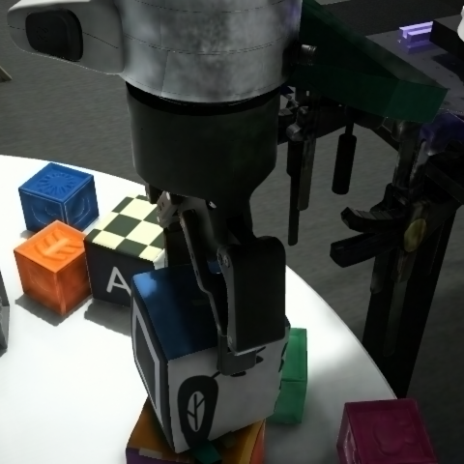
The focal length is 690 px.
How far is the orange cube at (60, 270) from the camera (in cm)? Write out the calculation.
Actual size ≈ 7.4 cm
Edges: (35, 234), (81, 302)
Apparent size = √((81 - 35)² + (302 - 234)²) = 82 px
Depth = focal length × actual size / apparent size = 690 × 7.4 / 82 = 62.3 cm
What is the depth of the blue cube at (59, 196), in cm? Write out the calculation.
Actual size ≈ 7.6 cm
Edges: (20, 198), (96, 196)
Apparent size = √((96 - 20)² + (198 - 196)²) = 76 px
Depth = focal length × actual size / apparent size = 690 × 7.6 / 76 = 69.0 cm
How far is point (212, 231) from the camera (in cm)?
34.0
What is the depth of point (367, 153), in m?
2.29
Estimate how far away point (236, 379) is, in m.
0.41
